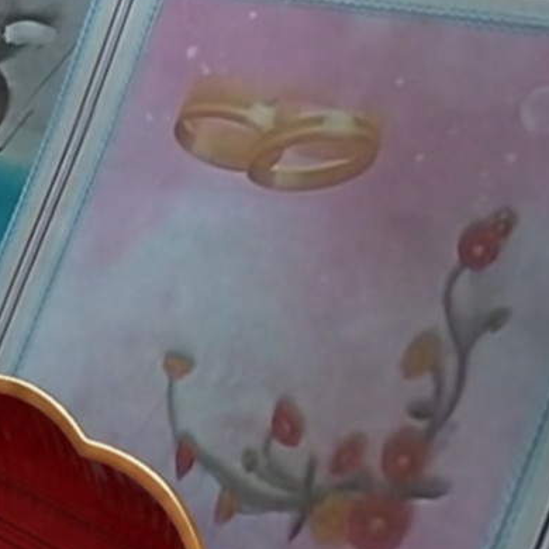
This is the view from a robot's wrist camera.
the spot at (224, 337) depth estimate - 24.7 cm
Euclidean distance the spot at (48, 346) to the spot at (510, 92) - 12.0 cm
the spot at (147, 33) distance from viewpoint - 28.5 cm
depth of the spot at (510, 92) - 23.3 cm
the spot at (48, 346) depth value - 26.9 cm
depth to the spot at (182, 301) - 25.5 cm
the spot at (51, 382) z distance from camera - 26.6 cm
